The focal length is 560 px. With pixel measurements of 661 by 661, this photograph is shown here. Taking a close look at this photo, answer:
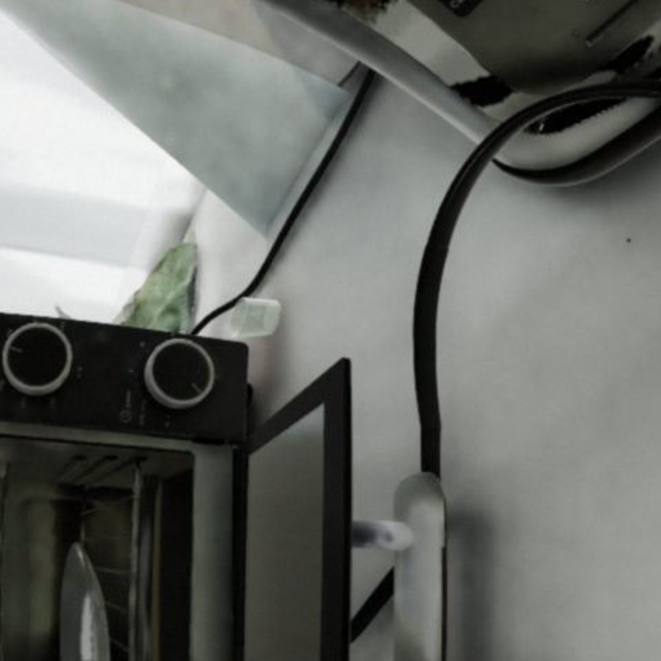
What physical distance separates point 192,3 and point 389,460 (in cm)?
28.8

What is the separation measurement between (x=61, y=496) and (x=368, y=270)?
361mm

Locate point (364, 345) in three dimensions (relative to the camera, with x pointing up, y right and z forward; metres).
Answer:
(-0.008, 0.018, 0.296)

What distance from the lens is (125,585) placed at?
45.6cm

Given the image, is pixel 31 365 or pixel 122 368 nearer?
pixel 31 365

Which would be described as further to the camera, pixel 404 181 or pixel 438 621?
pixel 404 181

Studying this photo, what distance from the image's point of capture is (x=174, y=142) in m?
0.399

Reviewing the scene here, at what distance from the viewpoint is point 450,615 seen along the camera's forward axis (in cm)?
20.0

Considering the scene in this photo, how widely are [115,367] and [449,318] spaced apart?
20.4 cm

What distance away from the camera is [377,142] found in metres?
0.332

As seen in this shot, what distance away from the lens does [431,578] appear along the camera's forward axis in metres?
0.180

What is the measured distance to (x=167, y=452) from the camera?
0.330 m

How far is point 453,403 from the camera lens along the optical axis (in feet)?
0.763

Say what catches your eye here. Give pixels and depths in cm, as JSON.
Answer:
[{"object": "white paper towel roll", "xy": [200, 42], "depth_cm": 32.4}]

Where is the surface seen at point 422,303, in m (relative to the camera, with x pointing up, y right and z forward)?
(0.009, 0.029, 0.175)

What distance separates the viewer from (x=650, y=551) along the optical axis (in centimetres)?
14.3

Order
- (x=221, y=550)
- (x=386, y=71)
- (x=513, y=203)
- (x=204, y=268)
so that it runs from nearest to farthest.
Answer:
(x=386, y=71), (x=513, y=203), (x=221, y=550), (x=204, y=268)

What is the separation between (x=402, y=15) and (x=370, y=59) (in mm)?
23
